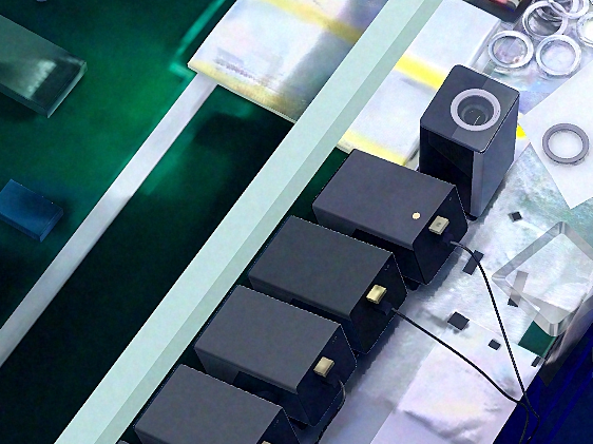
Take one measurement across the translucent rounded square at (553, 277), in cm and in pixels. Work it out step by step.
Actual span: about 16.4 cm
Endpoints: (528, 246), (583, 315)
Span in the image = sqrt((583 - 528)^2 + (315 - 246)^2) = 88 px
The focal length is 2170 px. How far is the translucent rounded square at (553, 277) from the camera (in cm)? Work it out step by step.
Distance from the camera = focal length * actual span / span in the image = 2170 * 16.4 / 88 = 404.4 cm
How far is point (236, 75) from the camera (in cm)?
407.8
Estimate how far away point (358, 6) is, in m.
4.144
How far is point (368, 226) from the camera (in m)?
3.749
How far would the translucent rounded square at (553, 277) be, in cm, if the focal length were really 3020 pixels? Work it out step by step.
Distance from the camera = focal length * actual span / span in the image = 3020 * 16.4 / 88 = 562.8 cm
